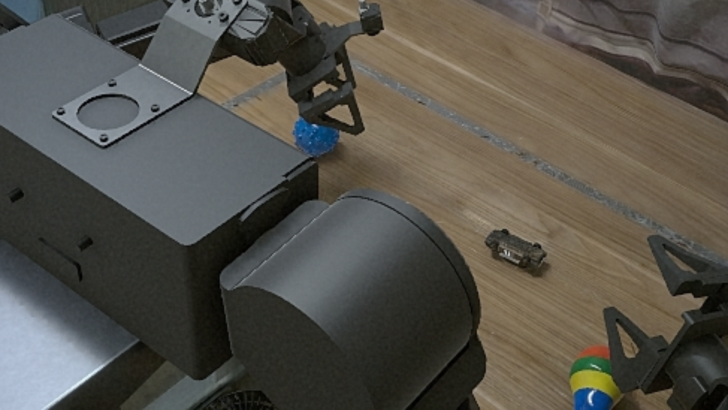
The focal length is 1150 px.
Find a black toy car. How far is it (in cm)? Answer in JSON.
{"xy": [531, 253], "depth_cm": 135.4}
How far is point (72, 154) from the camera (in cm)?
71.2
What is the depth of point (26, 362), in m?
0.726
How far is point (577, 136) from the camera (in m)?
1.579
